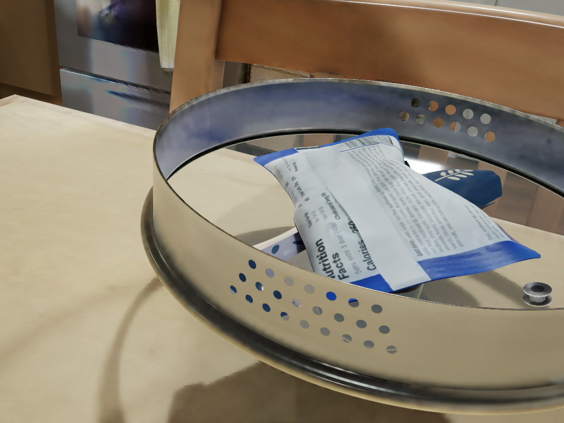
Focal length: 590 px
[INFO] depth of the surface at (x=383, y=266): 194 mm
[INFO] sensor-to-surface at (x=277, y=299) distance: 164 mm
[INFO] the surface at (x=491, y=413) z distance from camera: 160 mm
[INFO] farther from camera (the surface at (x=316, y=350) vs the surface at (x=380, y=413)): the surface at (x=380, y=413)
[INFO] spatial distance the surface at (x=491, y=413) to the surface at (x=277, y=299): 65 mm
